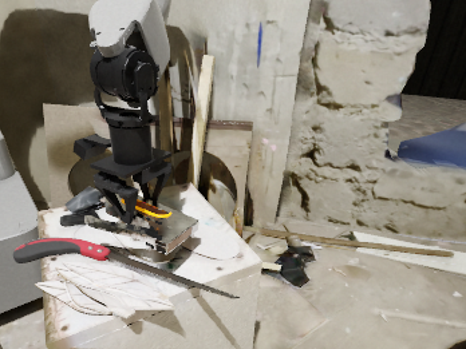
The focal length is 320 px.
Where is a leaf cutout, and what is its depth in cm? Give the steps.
Pixel: (125, 297)
Edges: (63, 277), (166, 310)
Apparent size = sqrt((166 - 63)**2 + (310 - 277)**2) = 108 px
Real size ~ 16.0 cm
Depth = focal length * real size / apparent size = 320 * 16.0 / 108 = 47.4 cm
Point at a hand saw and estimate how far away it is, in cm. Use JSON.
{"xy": [50, 245], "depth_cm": 51.0}
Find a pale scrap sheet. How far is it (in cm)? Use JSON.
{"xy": [441, 264], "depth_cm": 104.2}
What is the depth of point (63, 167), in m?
0.990
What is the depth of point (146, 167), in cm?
46.4
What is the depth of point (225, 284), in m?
0.520
